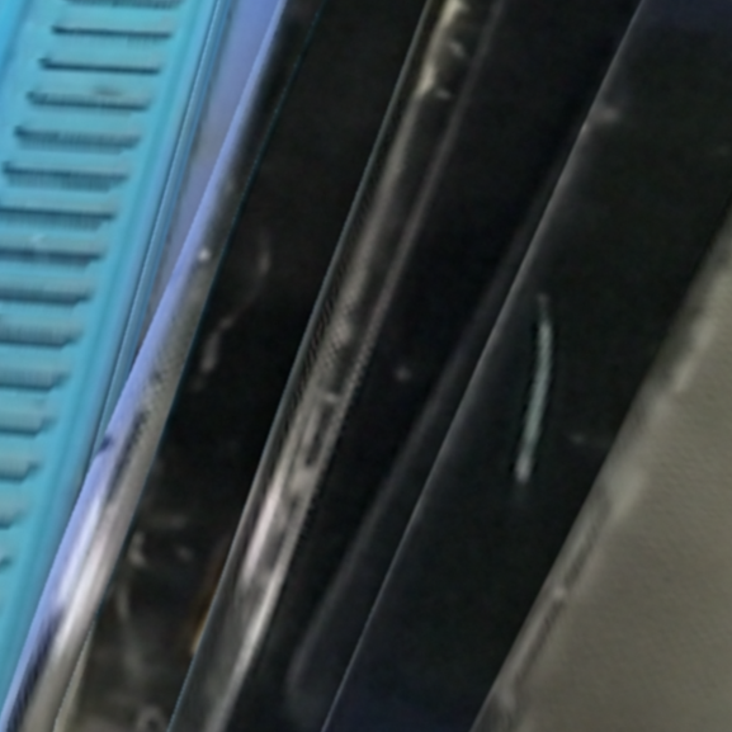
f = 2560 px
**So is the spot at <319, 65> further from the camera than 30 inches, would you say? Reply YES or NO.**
NO

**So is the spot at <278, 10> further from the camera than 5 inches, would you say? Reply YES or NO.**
YES

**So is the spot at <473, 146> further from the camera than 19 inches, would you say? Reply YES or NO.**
NO

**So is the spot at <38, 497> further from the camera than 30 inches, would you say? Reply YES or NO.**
NO

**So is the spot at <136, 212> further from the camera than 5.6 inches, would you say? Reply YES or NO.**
YES

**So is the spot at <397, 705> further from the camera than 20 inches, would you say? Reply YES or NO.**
NO

